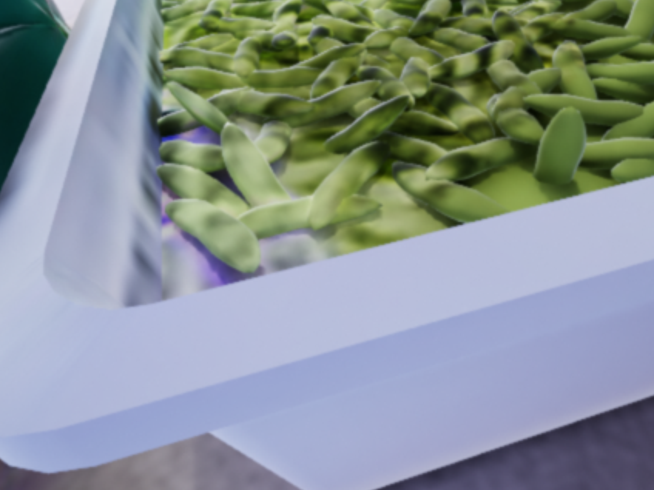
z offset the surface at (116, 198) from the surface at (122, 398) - 6 centimetres
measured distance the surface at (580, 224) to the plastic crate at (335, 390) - 4 centimetres
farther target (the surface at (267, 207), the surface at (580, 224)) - the surface at (267, 207)
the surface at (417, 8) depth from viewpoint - 24 centimetres
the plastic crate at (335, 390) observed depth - 7 centimetres
